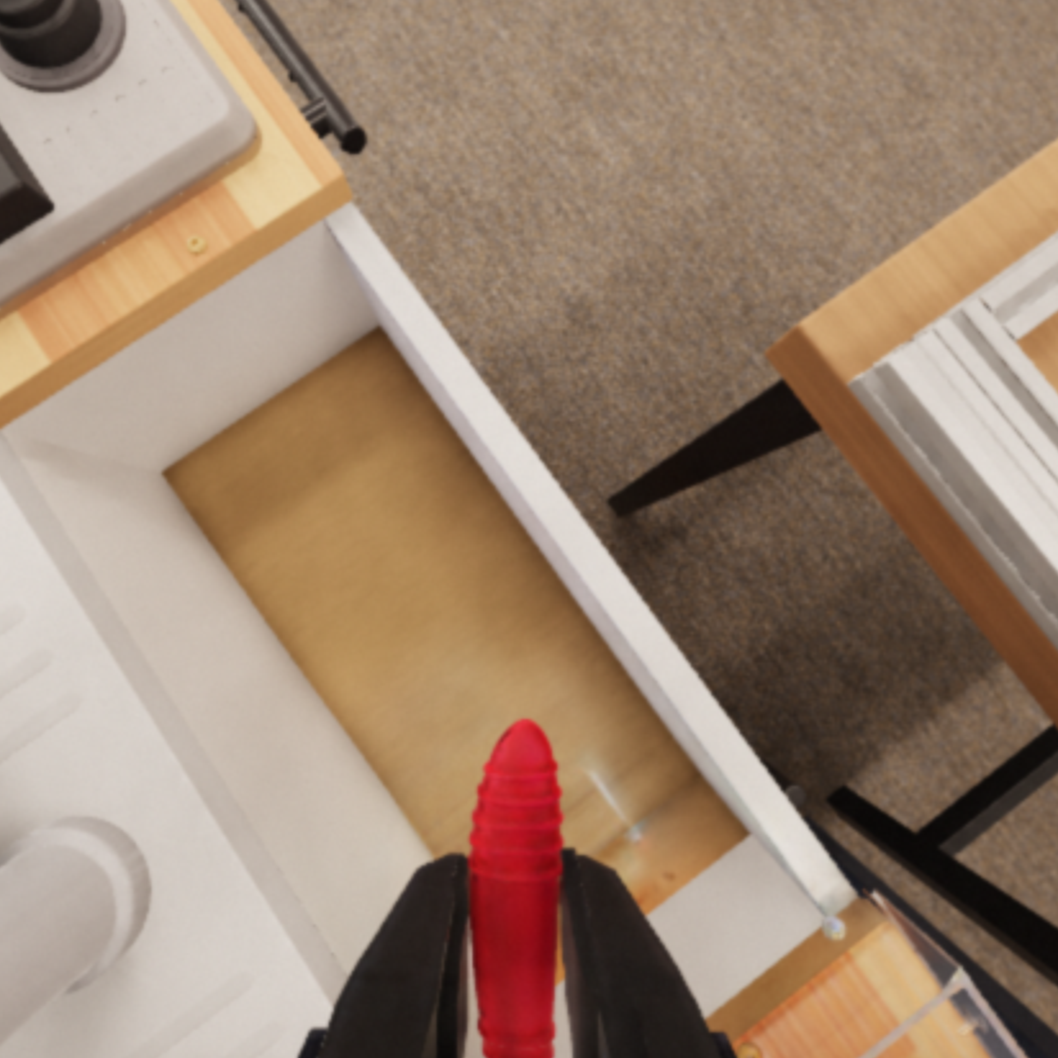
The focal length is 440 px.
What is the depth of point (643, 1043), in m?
0.063
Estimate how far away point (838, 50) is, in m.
0.754
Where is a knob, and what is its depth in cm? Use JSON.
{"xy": [50, 32], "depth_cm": 14.6}
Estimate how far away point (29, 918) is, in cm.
11.9
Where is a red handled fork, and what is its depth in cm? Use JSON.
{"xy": [514, 892], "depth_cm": 9.7}
